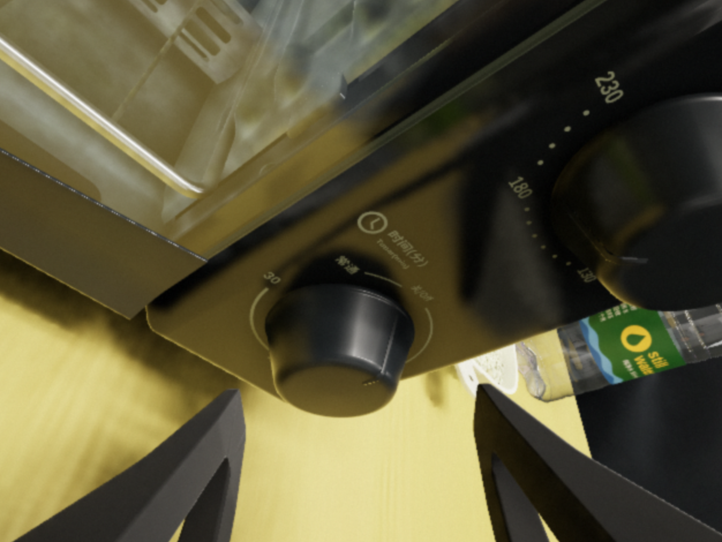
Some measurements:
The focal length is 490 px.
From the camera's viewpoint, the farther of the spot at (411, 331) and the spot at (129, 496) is the spot at (411, 331).
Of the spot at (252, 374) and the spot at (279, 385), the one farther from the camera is the spot at (252, 374).
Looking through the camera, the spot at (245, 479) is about 163 mm away.
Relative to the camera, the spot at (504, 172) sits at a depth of 85 mm.
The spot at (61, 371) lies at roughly 130 mm from the camera.
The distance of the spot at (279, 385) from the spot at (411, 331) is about 33 mm.
